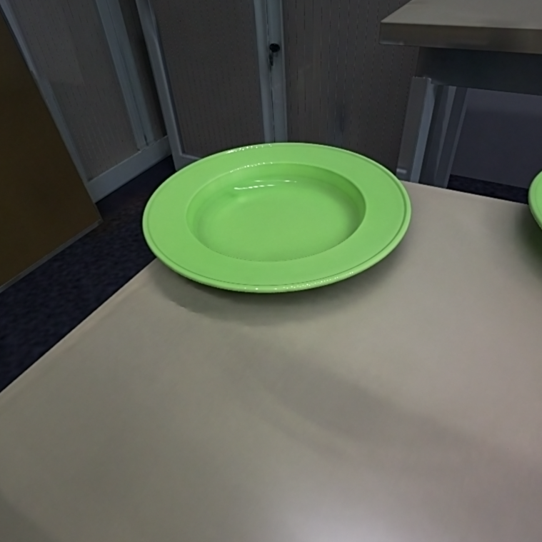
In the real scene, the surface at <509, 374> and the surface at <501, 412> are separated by 1.6 cm, point to point.
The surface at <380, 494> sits 11.1 cm from the camera.
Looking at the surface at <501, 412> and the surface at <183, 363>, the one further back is the surface at <183, 363>.
